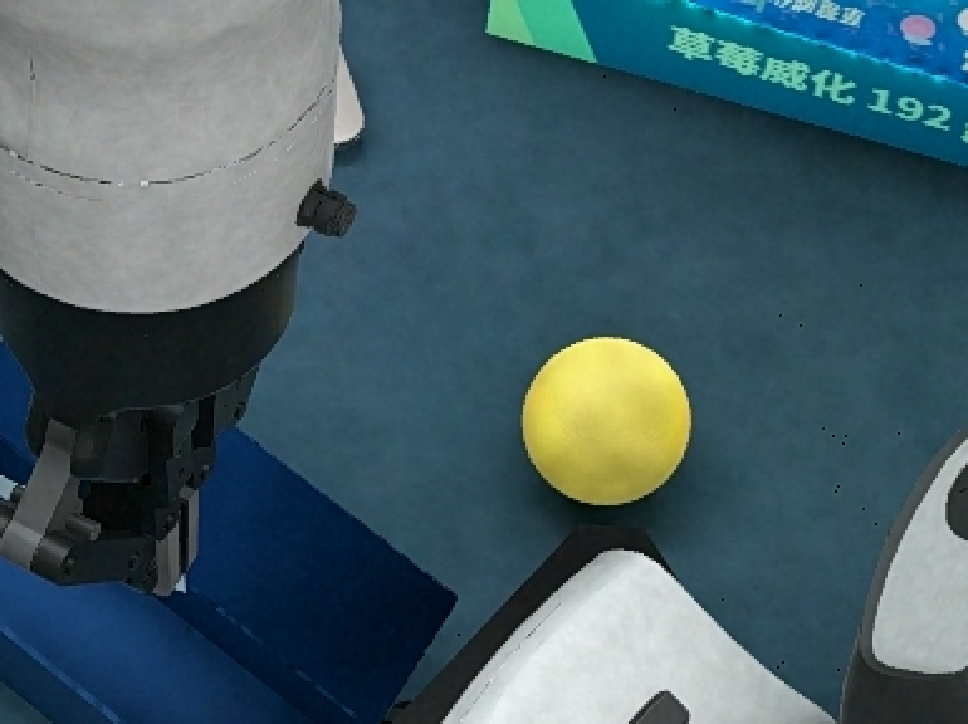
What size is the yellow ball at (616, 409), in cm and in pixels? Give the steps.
Actual size ≈ 5.0 cm
Edge pixels: (547, 479), (664, 362)
Size in pixels = √((664 − 547)² + (479 − 362)²) = 165 px
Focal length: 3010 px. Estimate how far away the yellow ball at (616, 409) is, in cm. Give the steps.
Distance from the camera = focal length × actual size / size in pixels = 3010 × 5.0 / 165 = 91.2 cm
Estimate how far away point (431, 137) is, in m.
1.013
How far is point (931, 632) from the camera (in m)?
0.618
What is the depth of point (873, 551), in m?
0.929
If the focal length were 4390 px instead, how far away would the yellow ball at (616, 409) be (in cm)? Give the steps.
Distance from the camera = focal length × actual size / size in pixels = 4390 × 5.0 / 165 = 133.0 cm
